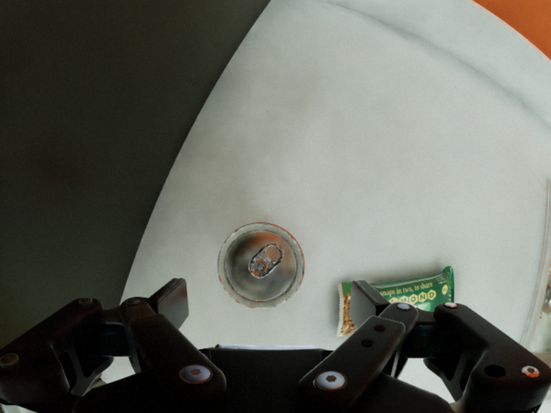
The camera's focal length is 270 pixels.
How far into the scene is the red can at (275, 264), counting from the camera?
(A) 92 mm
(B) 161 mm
(B) 161 mm
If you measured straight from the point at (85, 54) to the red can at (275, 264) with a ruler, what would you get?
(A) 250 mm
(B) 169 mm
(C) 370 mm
(B) 169 mm
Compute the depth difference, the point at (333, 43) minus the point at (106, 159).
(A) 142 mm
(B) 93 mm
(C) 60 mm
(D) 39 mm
(A) 142 mm
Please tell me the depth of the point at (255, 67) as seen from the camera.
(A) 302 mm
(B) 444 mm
(A) 302 mm
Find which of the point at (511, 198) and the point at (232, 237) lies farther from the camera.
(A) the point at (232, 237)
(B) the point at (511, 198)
(B) the point at (511, 198)
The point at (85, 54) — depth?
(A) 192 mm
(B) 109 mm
(B) 109 mm
